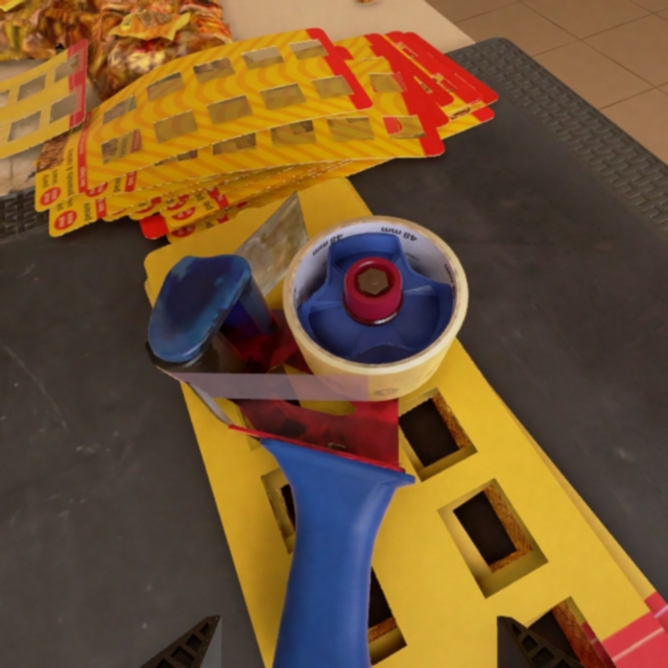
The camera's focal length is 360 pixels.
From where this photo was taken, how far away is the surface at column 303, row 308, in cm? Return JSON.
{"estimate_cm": 18.1}

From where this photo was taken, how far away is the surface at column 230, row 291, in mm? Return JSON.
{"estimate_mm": 166}

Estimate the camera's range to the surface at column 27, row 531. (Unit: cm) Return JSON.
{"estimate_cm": 21.3}

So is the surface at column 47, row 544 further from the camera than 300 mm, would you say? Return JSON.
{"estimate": false}

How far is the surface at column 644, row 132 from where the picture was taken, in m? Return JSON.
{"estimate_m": 1.411}

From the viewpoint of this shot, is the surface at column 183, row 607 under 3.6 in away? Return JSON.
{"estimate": false}

